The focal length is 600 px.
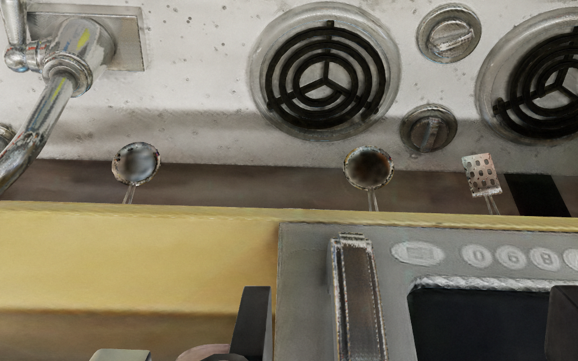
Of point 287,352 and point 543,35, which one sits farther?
point 543,35

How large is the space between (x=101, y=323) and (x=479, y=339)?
0.714ft

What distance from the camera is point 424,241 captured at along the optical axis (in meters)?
0.30

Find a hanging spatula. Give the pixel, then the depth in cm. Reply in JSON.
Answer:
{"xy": [495, 189], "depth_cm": 48.5}

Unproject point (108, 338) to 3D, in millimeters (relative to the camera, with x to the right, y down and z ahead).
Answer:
(-111, 97, 367)

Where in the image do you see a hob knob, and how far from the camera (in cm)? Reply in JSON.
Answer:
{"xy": [431, 138], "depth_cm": 54.5}

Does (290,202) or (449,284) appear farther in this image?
(290,202)

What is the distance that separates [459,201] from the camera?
22.13 inches

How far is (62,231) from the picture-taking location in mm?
309

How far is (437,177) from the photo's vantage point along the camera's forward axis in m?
0.59

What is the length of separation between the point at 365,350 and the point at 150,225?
0.14m

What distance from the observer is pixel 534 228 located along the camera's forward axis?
12.00 inches

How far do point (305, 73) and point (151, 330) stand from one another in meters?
0.26

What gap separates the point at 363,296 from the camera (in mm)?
226

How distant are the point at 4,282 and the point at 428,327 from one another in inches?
9.11

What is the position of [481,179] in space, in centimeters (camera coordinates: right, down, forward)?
(15.8, -0.1, 49.2)

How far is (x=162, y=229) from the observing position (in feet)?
1.01

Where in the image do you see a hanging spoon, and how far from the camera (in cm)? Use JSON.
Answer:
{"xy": [370, 174], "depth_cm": 49.4}

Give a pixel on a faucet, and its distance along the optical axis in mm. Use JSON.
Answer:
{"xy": [20, 150], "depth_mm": 374}

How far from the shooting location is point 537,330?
26.9 centimetres

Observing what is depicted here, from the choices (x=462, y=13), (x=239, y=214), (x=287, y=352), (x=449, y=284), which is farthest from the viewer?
(x=462, y=13)

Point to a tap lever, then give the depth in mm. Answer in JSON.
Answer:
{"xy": [15, 30], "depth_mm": 458}
